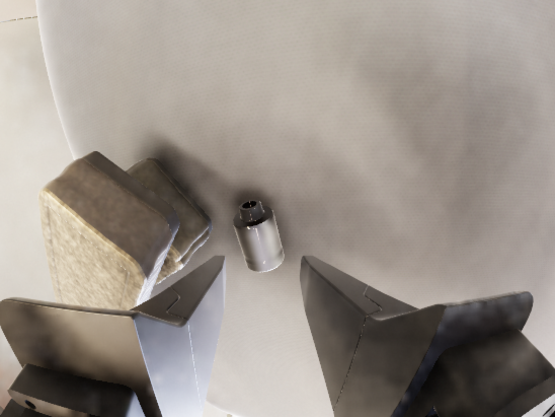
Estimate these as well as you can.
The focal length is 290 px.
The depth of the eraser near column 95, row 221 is 7.5 cm.
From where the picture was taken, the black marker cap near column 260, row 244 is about 11.7 cm away.
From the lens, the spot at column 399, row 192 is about 11.2 cm away.
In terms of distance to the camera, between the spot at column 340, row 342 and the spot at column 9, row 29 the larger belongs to the spot at column 9, row 29.
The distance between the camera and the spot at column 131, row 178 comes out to 9.4 cm.
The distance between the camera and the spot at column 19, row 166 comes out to 29.3 cm.
